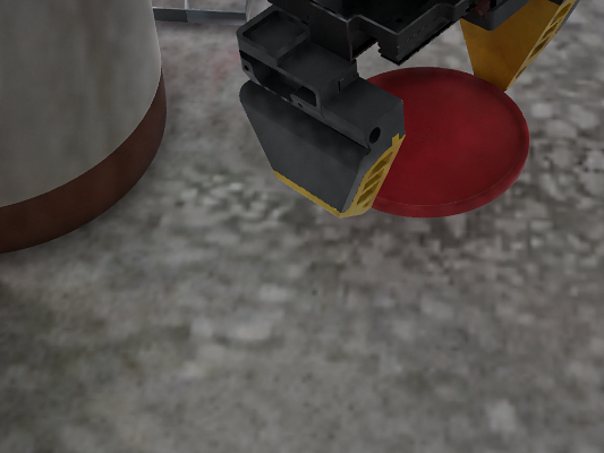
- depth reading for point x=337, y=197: 0.40 meters
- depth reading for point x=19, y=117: 0.44 meters
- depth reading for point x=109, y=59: 0.45 meters
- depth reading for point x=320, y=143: 0.39 meters
